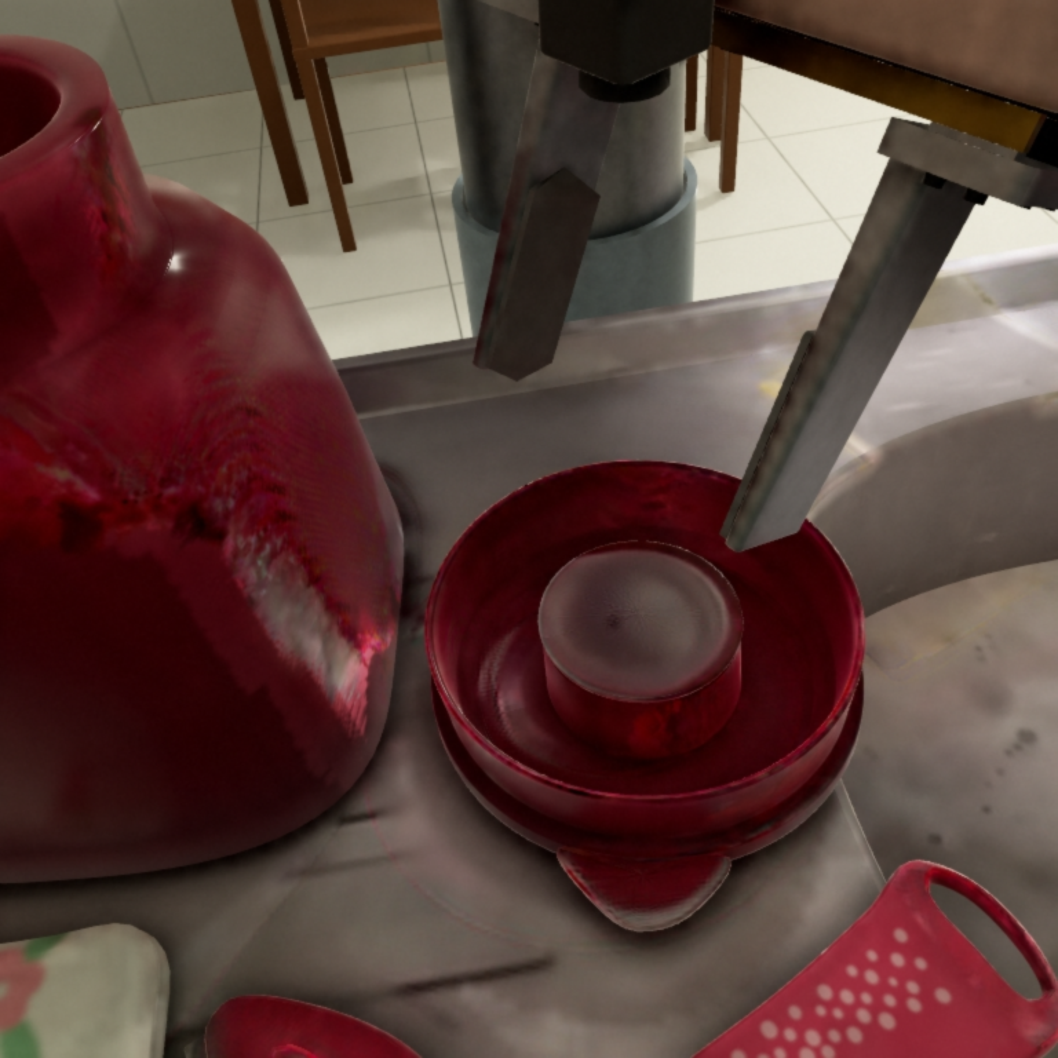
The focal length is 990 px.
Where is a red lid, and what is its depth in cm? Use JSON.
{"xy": [615, 711], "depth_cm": 28.1}
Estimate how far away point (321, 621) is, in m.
0.273
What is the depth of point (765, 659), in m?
0.315
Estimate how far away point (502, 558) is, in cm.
33.5
